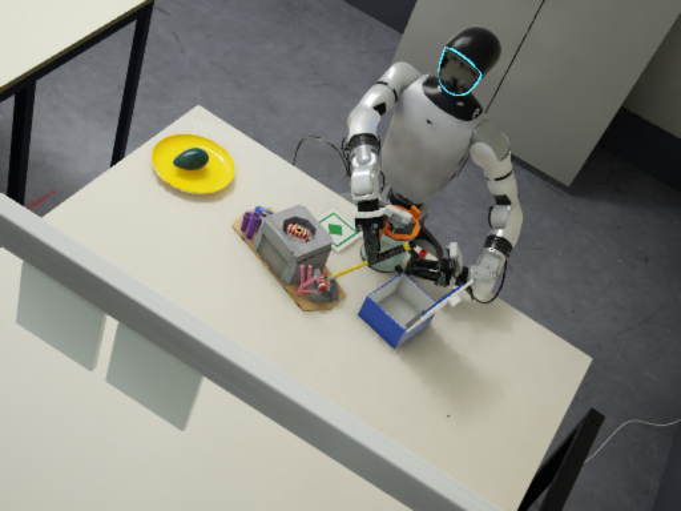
camera to the cool box at (406, 318) distance pls
[feet] Number only.
7.5
how far away is the reef at (297, 277) from the camera in this shot
[feet] Number only.
7.3
Which one is deeper in the image, point (597, 125) or point (229, 245)?
point (597, 125)
For the log: distance between the reef at (297, 277) and the cool box at (406, 318)? [feet] Number only.
0.9
Distance from camera to the dark green avocado at (188, 156): does it exceed 10 feet?
No
Which is further off, point (339, 221) or point (234, 471)?
point (339, 221)
